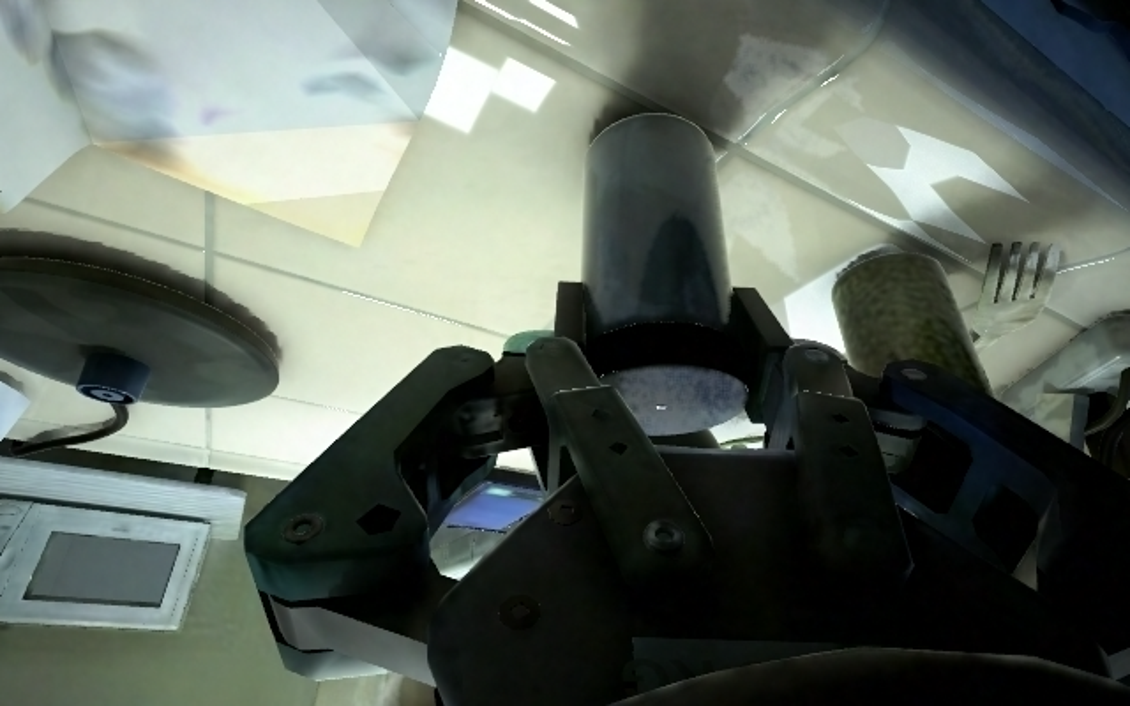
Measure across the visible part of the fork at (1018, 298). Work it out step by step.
Physical size ≈ 2.8 cm
Edges: (981, 289), (1045, 306)
Apparent size = √((1045 - 981)² + (306 - 289)²) = 66 px
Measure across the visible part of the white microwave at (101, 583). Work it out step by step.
Physical size ≈ 30.6 cm
Edges: (100, 629), (105, 512)
Apparent size = √((105 - 100)² + (629 - 512)²) = 117 px
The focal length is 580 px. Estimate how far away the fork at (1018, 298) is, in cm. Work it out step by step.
Depth = focal length · physical size / apparent size = 580 · 2.8 / 66 = 24.6 cm
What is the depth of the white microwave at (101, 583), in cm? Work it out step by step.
Depth = focal length · physical size / apparent size = 580 · 30.6 / 117 = 151.7 cm
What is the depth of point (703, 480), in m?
0.092
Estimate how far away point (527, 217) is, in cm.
22.0
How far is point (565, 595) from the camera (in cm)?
7.2
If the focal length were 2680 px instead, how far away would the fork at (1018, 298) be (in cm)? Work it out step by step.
Depth = focal length · physical size / apparent size = 2680 · 2.8 / 66 = 113.7 cm
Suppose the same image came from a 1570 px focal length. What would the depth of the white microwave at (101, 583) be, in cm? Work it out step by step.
Depth = focal length · physical size / apparent size = 1570 · 30.6 / 117 = 410.6 cm
